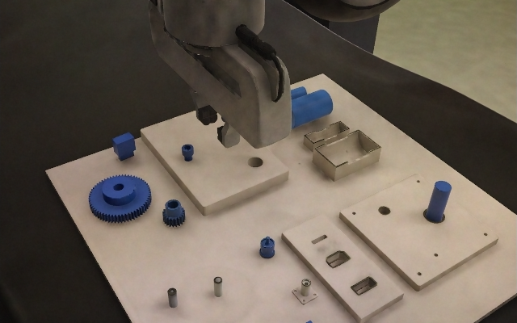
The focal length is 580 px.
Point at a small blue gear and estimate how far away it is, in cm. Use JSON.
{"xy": [173, 207], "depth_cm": 57.5}
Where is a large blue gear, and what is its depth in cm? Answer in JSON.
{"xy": [109, 199], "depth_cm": 57.4}
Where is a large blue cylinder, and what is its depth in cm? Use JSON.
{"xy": [320, 103], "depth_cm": 69.4}
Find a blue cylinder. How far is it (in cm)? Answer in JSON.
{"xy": [437, 197], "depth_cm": 55.5}
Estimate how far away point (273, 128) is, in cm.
48.6
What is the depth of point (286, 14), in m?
0.947
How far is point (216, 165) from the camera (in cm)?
62.3
